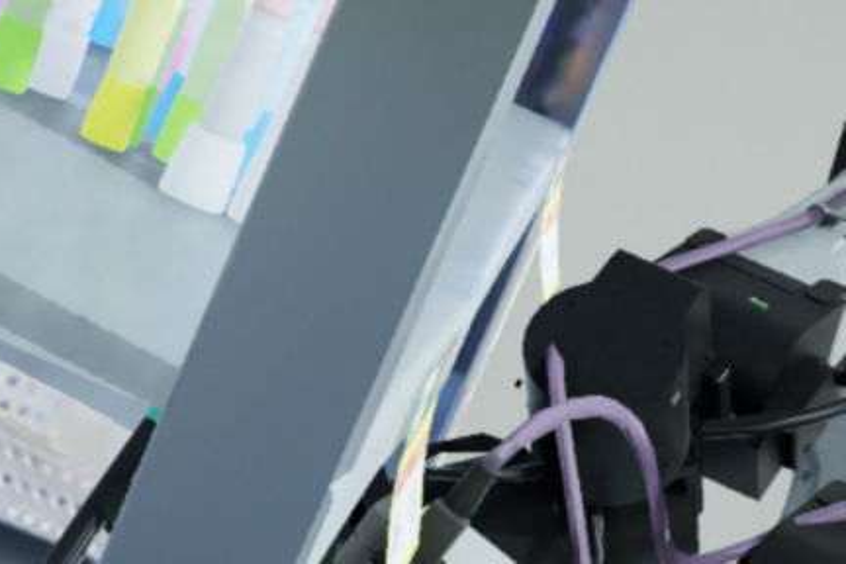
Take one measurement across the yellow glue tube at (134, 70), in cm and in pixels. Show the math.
Actual size ~ 1.4 cm
Endpoints: (109, 60), (152, 77)
Size in pixels = sqrt((152 - 109)**2 + (77 - 60)**2) = 46 px
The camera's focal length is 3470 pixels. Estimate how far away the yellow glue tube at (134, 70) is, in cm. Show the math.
Depth = focal length * actual size / size in pixels = 3470 * 1.4 / 46 = 105.6 cm
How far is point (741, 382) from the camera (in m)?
1.273
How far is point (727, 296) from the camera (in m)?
1.293
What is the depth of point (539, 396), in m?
1.191
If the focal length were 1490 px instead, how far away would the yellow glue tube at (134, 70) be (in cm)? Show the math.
Depth = focal length * actual size / size in pixels = 1490 * 1.4 / 46 = 45.3 cm
